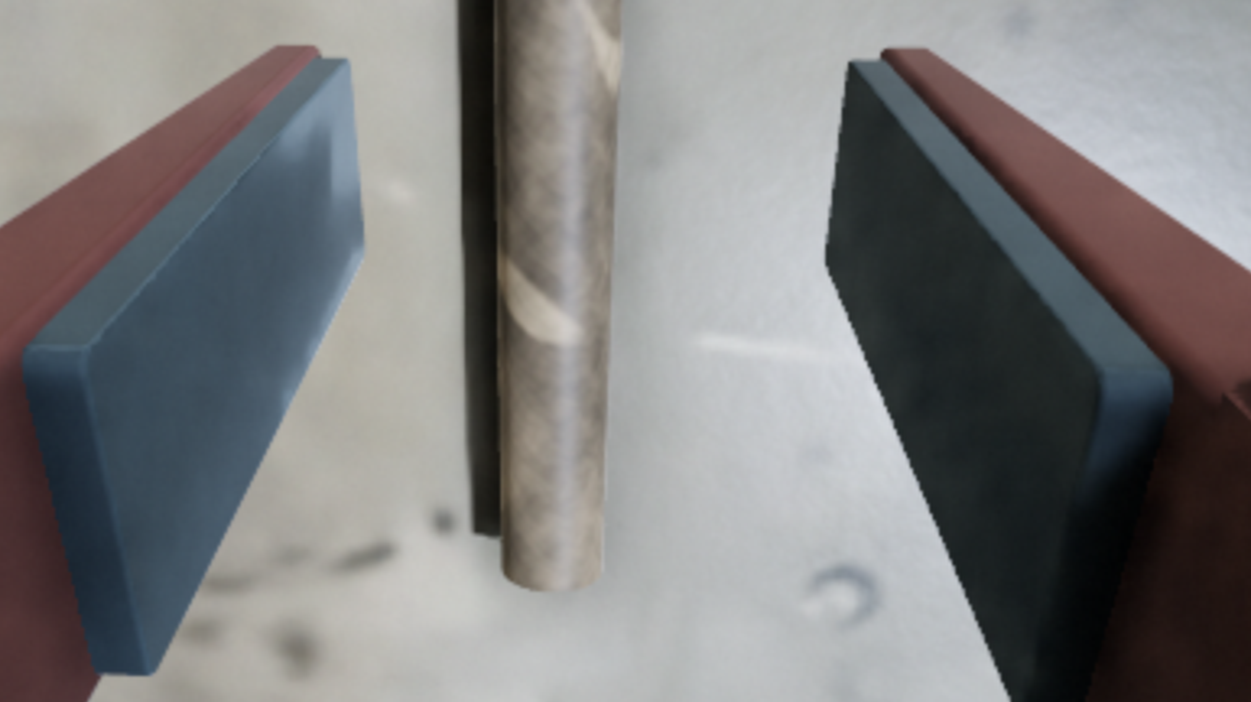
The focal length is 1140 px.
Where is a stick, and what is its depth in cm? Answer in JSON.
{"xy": [570, 255], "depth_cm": 20.5}
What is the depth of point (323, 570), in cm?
24.7
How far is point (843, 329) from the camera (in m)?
0.233
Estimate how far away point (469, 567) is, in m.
0.247
